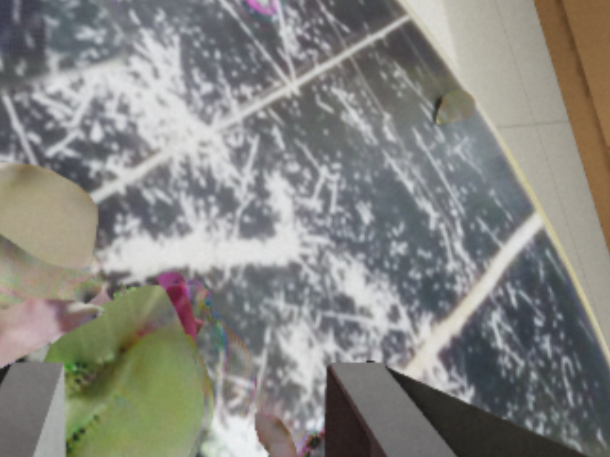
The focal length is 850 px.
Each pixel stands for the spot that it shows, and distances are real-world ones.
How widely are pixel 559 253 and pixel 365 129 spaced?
15.6cm

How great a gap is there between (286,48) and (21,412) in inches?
11.17

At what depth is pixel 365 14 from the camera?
0.398m

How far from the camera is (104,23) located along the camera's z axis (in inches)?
10.96

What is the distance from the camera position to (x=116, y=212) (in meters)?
0.265

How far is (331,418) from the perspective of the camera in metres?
0.099

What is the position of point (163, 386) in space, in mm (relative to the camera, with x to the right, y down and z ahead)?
(-29, 32, 173)

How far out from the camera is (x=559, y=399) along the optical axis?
0.438 metres

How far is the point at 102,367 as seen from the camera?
16.8 centimetres

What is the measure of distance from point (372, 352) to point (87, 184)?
5.50 inches

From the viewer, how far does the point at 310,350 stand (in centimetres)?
31.7

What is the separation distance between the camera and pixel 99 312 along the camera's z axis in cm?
16.3

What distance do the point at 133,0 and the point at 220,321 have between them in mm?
117

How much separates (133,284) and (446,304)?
16.9cm

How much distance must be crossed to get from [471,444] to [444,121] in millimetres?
347

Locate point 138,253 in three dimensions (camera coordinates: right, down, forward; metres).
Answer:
(-0.053, 0.008, 0.268)

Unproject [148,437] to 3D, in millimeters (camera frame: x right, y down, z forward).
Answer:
(-31, 41, 167)

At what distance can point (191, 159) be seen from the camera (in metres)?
0.294
